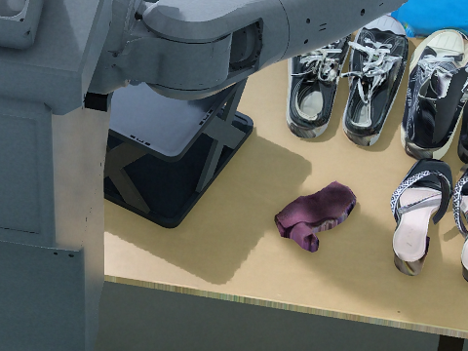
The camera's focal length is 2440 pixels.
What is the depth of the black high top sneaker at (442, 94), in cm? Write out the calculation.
Physical size ≈ 10.1 cm
Endpoints: (407, 86), (466, 101)
Size in the image = √((466 − 407)² + (101 − 86)²) = 61 px
Distance = focal length × physical size / size in the image = 2440 × 10.1 / 61 = 404.0 cm
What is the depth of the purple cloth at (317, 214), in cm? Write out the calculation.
Physical size ≈ 7.7 cm
Endpoints: (298, 197), (332, 228)
Size in the image = √((332 − 298)² + (228 − 197)²) = 46 px
Distance = focal length × physical size / size in the image = 2440 × 7.7 / 46 = 408.4 cm
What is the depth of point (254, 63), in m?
3.28
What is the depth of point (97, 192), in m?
3.55
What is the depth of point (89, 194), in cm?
345.7
